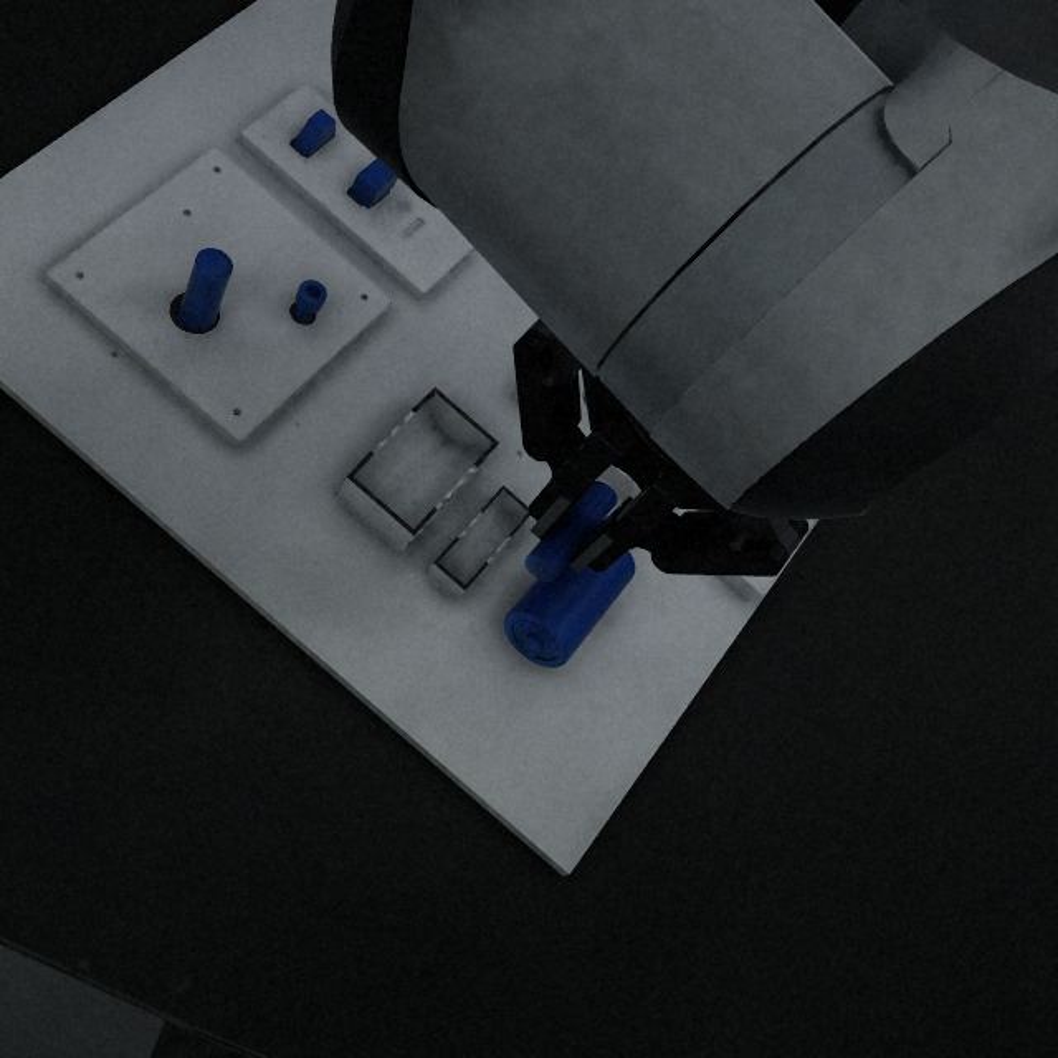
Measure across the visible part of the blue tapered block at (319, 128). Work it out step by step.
Real span ≈ 2.2 cm
Endpoints: (299, 149), (331, 117)
Span in the image = √((331 − 299)² + (149 − 117)²) = 45 px
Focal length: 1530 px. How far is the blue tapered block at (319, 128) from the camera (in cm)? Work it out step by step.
Depth = focal length × real span / span in the image = 1530 × 2.2 / 45 = 74.8 cm
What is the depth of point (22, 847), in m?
0.569
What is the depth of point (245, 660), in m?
0.632
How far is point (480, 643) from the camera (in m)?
0.669
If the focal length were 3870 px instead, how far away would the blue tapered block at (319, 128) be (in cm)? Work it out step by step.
Depth = focal length × real span / span in the image = 3870 × 2.2 / 45 = 189.2 cm
